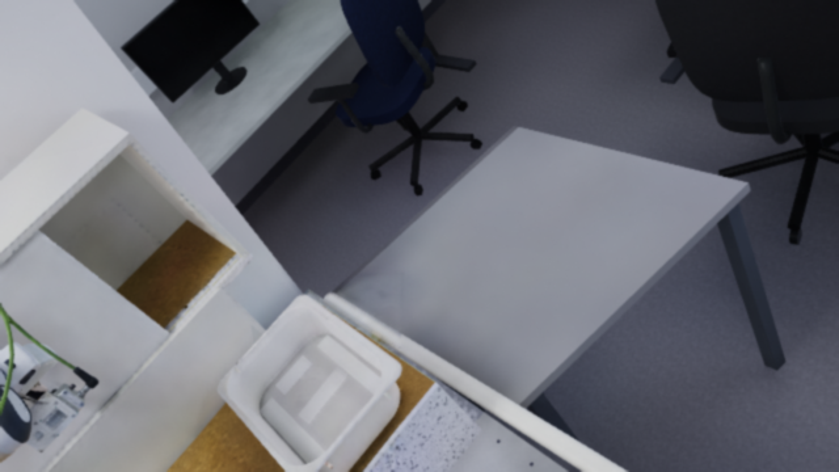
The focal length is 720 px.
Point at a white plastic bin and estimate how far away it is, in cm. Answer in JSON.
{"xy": [290, 388], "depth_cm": 164.6}
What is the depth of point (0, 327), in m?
1.376
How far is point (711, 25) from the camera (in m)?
1.915
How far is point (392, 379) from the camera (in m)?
1.382
